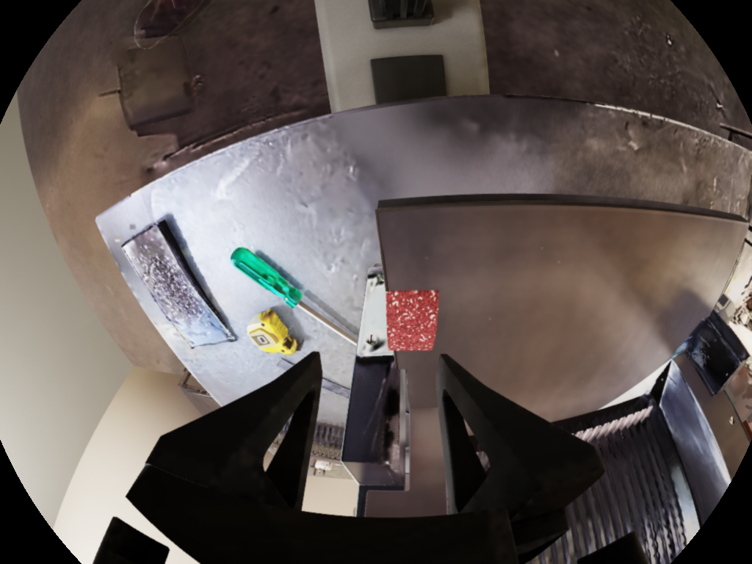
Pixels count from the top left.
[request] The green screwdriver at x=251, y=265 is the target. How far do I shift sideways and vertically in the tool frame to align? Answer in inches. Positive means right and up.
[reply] -5.4, -0.9
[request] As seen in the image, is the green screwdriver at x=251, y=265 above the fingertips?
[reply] yes
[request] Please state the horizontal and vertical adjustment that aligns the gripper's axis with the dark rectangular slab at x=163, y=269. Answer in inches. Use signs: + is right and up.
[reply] -11.6, -1.4
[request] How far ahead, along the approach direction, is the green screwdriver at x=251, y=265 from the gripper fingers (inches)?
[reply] 6.6
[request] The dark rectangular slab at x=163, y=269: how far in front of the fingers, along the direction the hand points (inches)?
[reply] 7.4
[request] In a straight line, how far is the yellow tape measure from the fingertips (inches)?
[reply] 10.3
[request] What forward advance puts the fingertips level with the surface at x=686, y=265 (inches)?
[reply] 0.8
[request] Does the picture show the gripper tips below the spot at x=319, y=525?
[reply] no
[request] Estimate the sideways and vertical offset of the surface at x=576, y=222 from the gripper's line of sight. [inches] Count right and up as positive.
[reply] 3.7, 2.4
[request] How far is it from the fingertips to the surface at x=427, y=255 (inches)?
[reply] 2.1
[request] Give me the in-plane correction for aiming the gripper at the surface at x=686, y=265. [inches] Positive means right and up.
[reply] 8.5, 1.7
